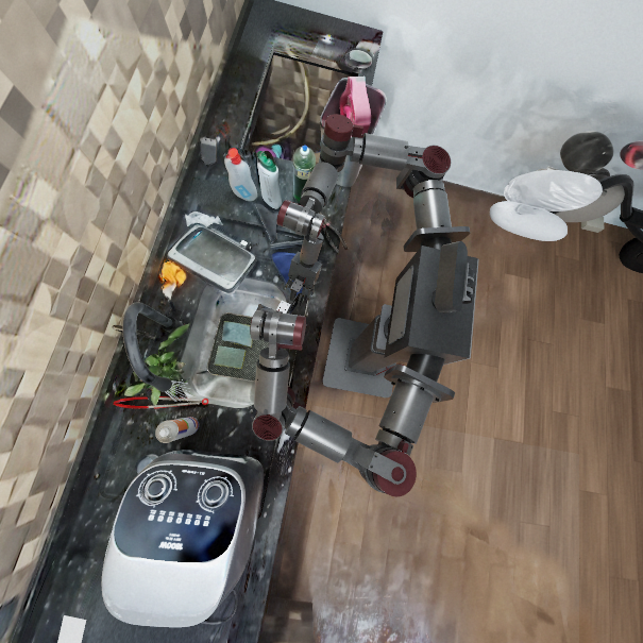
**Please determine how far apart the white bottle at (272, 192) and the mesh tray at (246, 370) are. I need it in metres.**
approximately 0.68 m

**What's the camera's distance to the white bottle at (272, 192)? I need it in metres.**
approximately 1.27 m

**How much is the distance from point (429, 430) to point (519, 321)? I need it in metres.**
approximately 0.96 m

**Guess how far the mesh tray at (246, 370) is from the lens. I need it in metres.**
approximately 1.46 m

